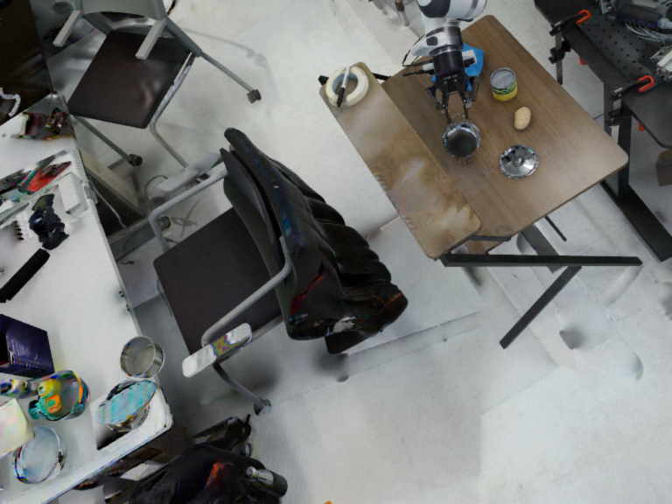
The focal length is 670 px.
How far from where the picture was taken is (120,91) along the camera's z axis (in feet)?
8.72

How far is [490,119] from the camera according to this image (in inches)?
70.02

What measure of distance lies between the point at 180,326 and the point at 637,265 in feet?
4.88

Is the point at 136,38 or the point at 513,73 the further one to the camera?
the point at 136,38

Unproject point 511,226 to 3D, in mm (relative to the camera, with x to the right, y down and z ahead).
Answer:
(432, -64, 1638)

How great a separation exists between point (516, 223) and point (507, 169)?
156 mm

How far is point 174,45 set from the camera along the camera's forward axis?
2.67 metres

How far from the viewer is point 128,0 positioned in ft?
8.49

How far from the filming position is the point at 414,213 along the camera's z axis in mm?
1597

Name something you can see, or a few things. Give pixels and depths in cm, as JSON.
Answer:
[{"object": "silver pot", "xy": [463, 133], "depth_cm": 166.9}, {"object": "cream tape roll", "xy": [358, 90], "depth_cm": 177.0}, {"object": "pot lid", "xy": [509, 163], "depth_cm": 170.5}]

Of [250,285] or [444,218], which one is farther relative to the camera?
[250,285]

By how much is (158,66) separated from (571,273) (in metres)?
1.76

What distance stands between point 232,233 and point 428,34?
0.91 metres

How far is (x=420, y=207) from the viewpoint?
1.60m

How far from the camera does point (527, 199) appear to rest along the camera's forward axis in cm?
165.3

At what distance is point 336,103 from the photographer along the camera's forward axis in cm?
178.6

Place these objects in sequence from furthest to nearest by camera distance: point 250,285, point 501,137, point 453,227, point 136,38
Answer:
point 136,38, point 250,285, point 501,137, point 453,227

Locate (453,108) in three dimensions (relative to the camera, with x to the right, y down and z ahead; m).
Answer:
(0.324, -0.396, 1.831)
